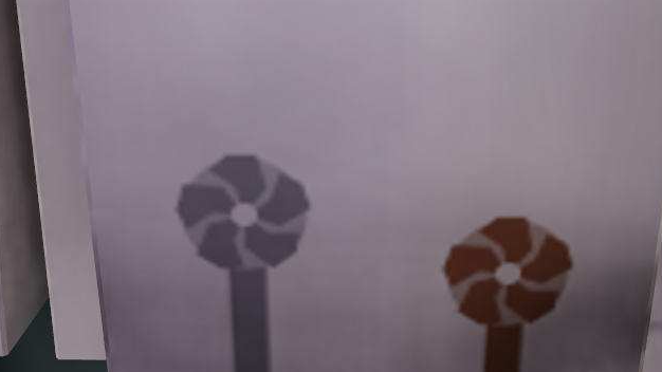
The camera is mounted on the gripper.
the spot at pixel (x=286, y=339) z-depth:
10.2 cm
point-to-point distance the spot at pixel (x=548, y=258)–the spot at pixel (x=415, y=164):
2.1 cm
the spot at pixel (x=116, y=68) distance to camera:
8.9 cm
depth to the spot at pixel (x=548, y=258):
9.8 cm
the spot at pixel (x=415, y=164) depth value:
9.4 cm
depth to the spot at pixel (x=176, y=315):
10.1 cm
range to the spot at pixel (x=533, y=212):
9.6 cm
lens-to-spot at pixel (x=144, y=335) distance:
10.2 cm
